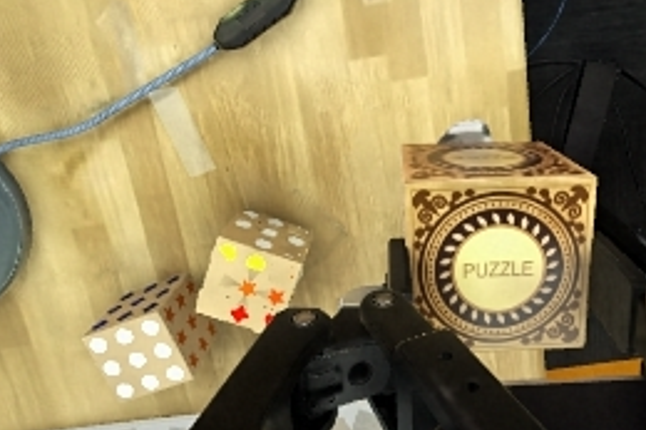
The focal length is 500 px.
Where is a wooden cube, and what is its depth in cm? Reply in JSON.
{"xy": [272, 249], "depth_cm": 31.9}
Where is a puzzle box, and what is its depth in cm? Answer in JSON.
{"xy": [505, 247], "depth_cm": 15.2}
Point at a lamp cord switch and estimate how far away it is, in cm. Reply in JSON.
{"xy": [264, 1], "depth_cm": 31.5}
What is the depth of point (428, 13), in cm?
33.6
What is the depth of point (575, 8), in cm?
104.8
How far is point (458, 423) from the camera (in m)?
0.076
